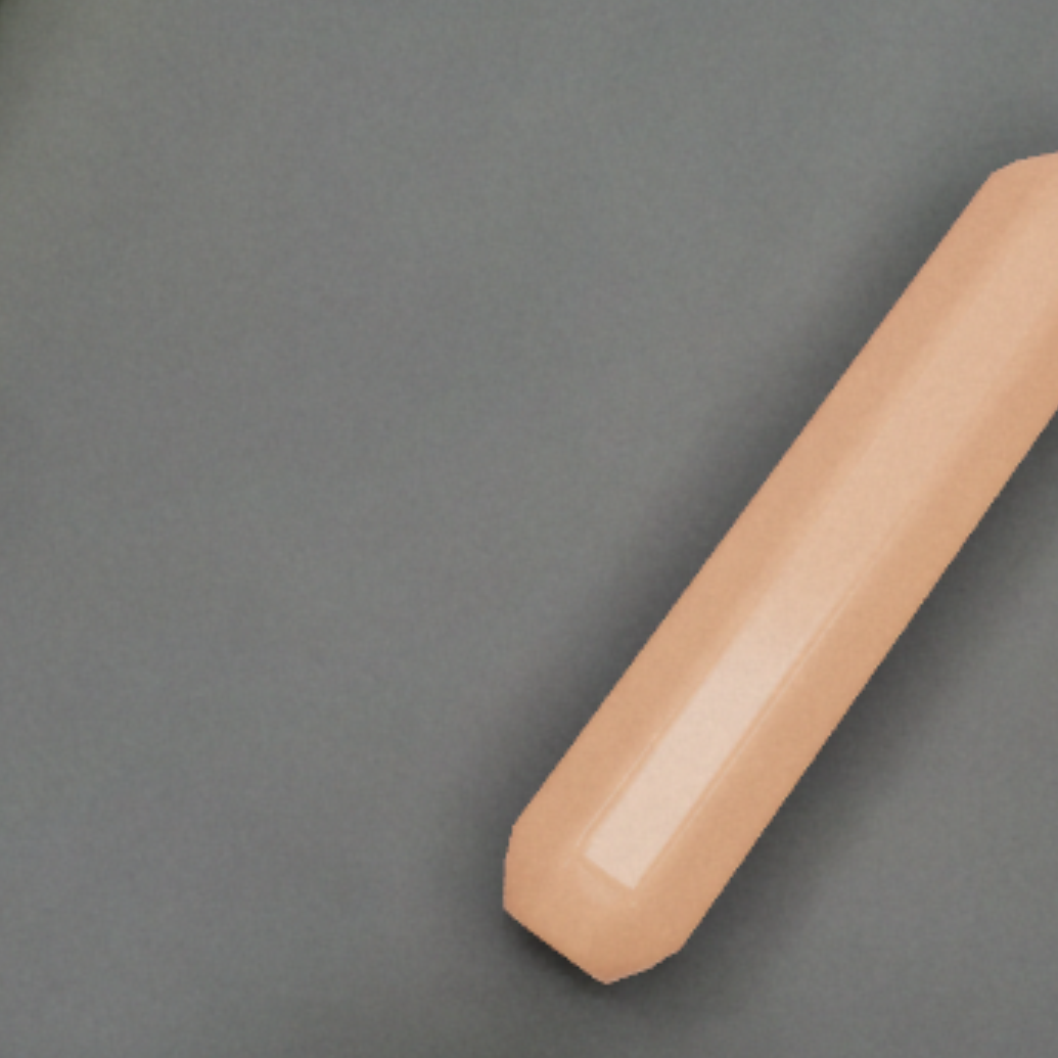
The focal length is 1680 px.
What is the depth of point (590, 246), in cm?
17.1
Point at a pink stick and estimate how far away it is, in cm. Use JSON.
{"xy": [820, 510], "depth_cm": 14.6}
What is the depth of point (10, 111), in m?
0.173
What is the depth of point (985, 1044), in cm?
15.4
